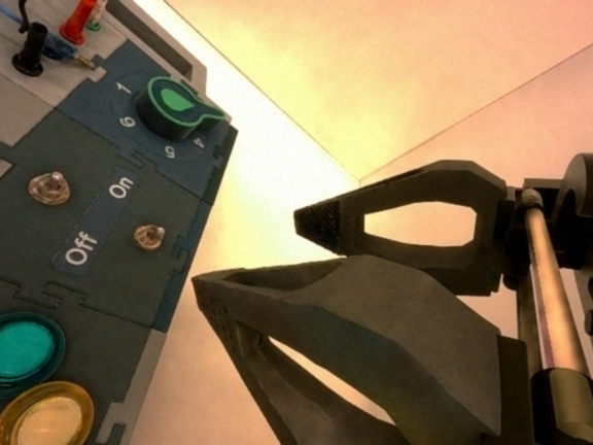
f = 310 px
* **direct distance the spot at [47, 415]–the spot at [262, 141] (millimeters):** 412
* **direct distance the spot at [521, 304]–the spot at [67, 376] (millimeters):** 188
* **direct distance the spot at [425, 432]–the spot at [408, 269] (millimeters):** 23
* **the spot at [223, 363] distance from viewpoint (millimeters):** 297
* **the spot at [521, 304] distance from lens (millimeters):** 90
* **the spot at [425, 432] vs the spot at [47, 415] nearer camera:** spot at [425, 432]
